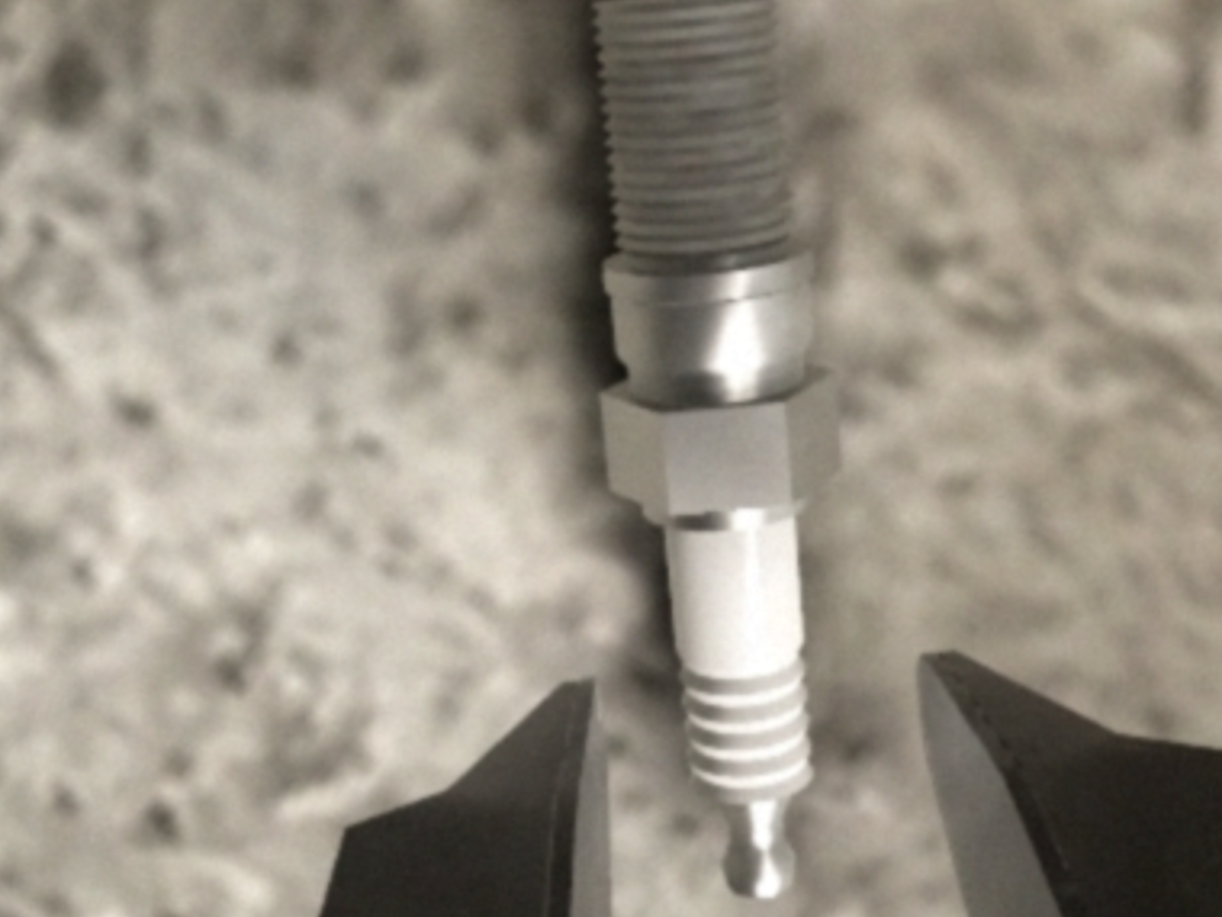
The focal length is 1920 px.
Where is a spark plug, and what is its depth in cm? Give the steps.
Pixel: (718, 477)
Edges: (605, 436), (839, 412)
Span in pixels = sqrt((839 - 605)^2 + (436 - 412)^2) = 235 px
Real span: about 1.8 cm
Depth = focal length * real span / span in pixels = 1920 * 1.8 / 235 = 14.7 cm
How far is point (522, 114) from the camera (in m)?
0.15
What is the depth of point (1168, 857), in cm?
9.2
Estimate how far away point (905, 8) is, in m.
0.15
